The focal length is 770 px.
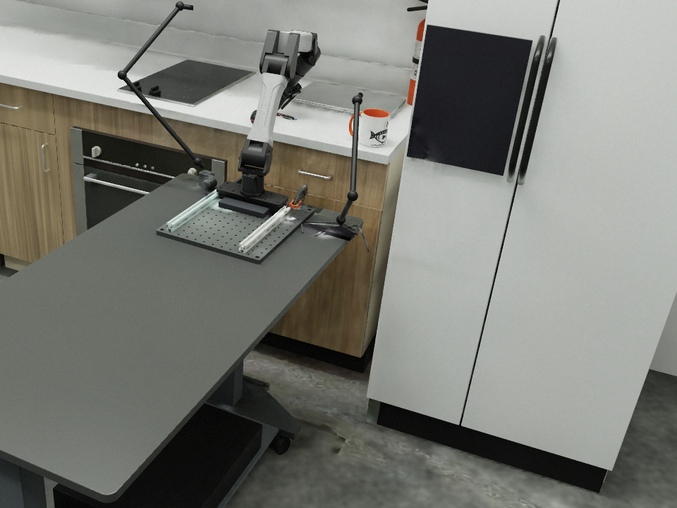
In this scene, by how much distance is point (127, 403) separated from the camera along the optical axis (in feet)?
4.627

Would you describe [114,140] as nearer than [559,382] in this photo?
No

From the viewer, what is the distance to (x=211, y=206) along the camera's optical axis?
215.7 centimetres

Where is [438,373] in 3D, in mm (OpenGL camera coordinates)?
(303, -364, -2376)

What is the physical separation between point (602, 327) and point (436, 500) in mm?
694

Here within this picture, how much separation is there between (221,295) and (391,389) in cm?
87.4

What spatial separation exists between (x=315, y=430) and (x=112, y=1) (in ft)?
6.228

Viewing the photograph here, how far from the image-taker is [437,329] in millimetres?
2314

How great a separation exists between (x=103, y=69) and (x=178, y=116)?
1.757 feet

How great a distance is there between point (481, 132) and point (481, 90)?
0.361 ft

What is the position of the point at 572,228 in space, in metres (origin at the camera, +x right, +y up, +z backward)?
(0.610, 0.065, -2.061)

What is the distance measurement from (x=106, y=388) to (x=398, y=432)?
1312mm

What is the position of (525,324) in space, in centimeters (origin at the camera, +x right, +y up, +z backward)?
(52.7, -19.8, -221.6)

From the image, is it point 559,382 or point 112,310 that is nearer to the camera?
point 112,310

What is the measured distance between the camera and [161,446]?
133.3cm

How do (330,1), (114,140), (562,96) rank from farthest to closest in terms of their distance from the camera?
1. (330,1)
2. (114,140)
3. (562,96)

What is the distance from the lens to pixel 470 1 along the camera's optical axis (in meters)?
1.907

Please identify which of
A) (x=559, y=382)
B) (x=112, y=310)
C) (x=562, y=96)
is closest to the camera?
(x=112, y=310)

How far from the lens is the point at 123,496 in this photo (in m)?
1.930

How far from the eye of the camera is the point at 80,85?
8.614ft

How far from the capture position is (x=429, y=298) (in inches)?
89.72

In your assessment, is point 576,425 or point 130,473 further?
point 576,425

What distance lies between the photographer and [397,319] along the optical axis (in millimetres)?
2343
